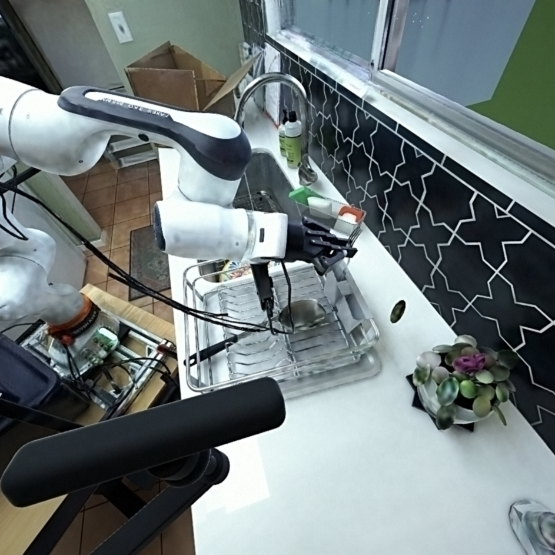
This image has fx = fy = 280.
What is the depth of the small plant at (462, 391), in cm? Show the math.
Physical span ≈ 15.4 cm
Endpoints: (459, 423), (469, 335)
Span in the image = sqrt((469 - 459)^2 + (423 - 335)^2) = 89 px
Depth = focal length * physical span / span in the image = 280 * 15.4 / 89 = 48.4 cm
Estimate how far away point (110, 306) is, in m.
1.06
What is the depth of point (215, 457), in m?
0.28
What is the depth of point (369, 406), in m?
0.57
